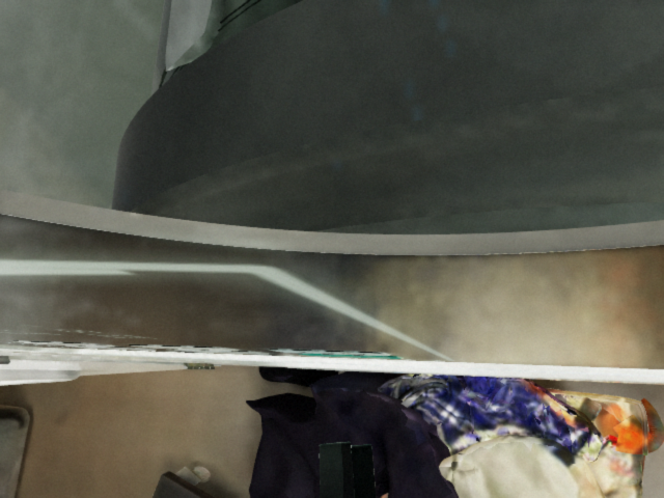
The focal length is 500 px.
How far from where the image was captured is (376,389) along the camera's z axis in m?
0.819

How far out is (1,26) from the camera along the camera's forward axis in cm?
34.2

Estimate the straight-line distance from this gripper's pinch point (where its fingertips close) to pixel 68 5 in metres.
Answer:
0.430

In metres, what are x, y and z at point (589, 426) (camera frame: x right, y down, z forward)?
(0.334, 0.230, 0.652)

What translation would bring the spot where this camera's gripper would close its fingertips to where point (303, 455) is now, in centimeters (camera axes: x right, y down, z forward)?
(-5.1, 30.1, 73.6)

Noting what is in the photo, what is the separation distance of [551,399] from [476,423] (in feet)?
0.353

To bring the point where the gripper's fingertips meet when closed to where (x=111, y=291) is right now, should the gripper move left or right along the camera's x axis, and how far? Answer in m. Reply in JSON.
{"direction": "left", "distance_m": 0.016}

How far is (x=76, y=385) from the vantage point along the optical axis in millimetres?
1309

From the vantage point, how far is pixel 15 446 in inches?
50.31

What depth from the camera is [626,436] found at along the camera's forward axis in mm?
629

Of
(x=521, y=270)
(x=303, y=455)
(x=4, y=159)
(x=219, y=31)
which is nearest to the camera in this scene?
(x=521, y=270)

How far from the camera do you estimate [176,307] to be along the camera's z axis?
3.7cm

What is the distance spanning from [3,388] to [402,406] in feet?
3.906

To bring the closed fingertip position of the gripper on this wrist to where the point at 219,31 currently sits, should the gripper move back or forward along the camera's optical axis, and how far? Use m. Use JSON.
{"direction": "forward", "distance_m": 0.136}

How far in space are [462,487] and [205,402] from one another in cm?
68.8

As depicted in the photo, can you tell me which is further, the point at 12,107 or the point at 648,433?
the point at 648,433

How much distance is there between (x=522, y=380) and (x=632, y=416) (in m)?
0.135

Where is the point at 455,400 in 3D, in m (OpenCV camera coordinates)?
(0.182, 0.223, 0.739)

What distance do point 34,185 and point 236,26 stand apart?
0.719 feet

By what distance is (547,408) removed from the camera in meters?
0.682

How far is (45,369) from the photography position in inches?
22.21

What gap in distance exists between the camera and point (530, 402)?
2.248 feet

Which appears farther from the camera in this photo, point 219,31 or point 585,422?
point 585,422

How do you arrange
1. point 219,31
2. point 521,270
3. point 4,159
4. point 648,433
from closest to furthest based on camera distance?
point 521,270, point 219,31, point 4,159, point 648,433

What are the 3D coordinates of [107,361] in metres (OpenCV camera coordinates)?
(-0.222, 0.111, 0.497)

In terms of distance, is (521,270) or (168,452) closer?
(521,270)

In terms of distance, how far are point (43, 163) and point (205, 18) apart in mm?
207
